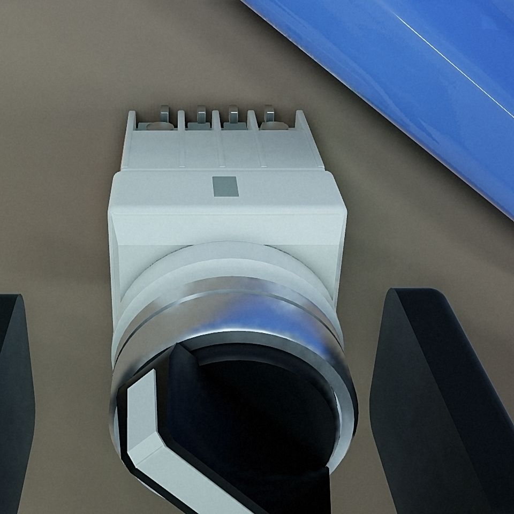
| gripper-frame offset to the spot at 205,214 (centimetres) | right: 0.0; up: 1.6; forward: 0.5 |
| gripper-frame offset to the spot at 474,181 (centimetres) | right: 3.7; up: 1.7; forward: 1.4 |
